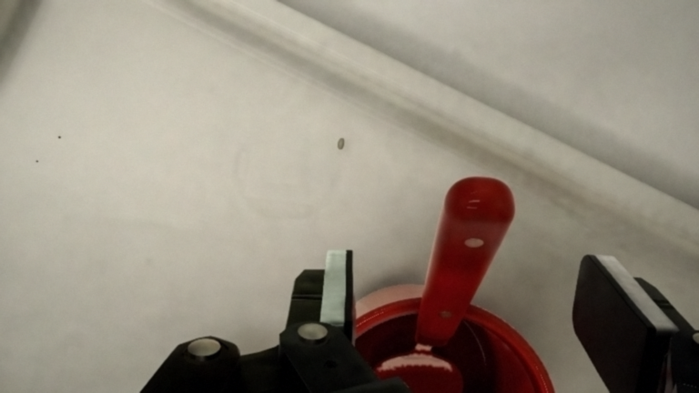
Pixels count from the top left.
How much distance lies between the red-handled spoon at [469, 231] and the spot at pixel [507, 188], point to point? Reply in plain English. The direct distance between the red-handled spoon at [469, 231] and the spot at pixel [507, 188] works out to 1.4 centimetres.
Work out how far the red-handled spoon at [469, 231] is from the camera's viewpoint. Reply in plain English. The red-handled spoon at [469, 231] has a depth from the camera of 16.0 centimetres.
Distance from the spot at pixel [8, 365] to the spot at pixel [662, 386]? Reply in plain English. A string stretched from the spot at pixel [662, 386] to the spot at pixel [8, 365] would measure 28.9 centimetres.
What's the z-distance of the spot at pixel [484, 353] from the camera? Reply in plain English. The z-distance from the camera to the spot at pixel [484, 353] is 30.8 centimetres.
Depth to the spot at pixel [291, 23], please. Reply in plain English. The image puts the spot at pixel [291, 23] at a depth of 28.7 centimetres.
